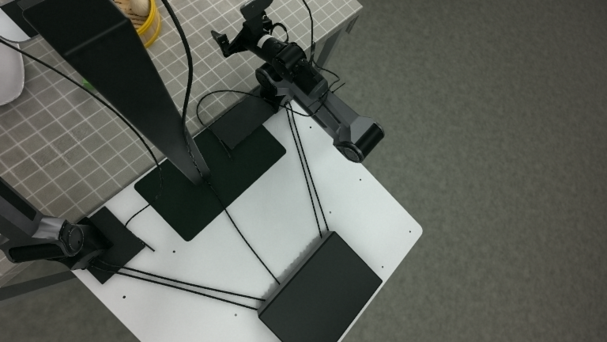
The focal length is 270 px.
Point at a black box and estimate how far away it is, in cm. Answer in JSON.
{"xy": [316, 282], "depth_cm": 68.5}
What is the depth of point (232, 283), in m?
0.691
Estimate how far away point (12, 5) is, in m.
0.194
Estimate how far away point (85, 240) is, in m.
0.575
